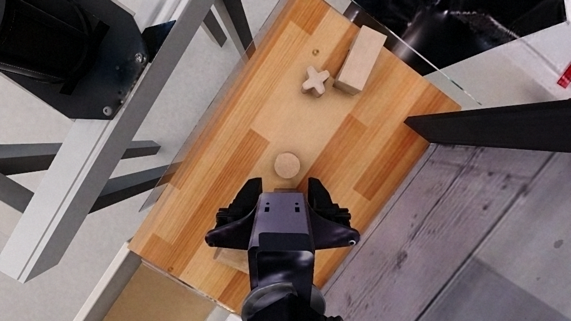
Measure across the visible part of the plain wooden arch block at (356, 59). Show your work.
Real size ≈ 3.0 cm
Edges: (347, 55), (372, 67)
Size in pixels = √((372 - 347)² + (67 - 55)²) = 28 px
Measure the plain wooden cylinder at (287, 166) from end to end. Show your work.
Real size ≈ 3.1 cm
Edges: (287, 151), (287, 178)
Size in pixels = 178 - 151 = 27 px
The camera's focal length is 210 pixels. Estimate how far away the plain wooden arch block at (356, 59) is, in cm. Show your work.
Depth = focal length × real size / size in pixels = 210 × 3.0 / 28 = 22.5 cm
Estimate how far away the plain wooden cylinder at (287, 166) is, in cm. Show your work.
Depth = focal length × real size / size in pixels = 210 × 3.1 / 27 = 24.1 cm
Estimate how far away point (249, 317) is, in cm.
9.5
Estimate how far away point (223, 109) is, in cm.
25.0
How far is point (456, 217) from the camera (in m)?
0.169
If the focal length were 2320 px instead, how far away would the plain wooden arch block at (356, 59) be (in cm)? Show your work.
Depth = focal length × real size / size in pixels = 2320 × 3.0 / 28 = 248.6 cm
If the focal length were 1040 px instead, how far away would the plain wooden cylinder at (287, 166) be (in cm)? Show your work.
Depth = focal length × real size / size in pixels = 1040 × 3.1 / 27 = 119.4 cm
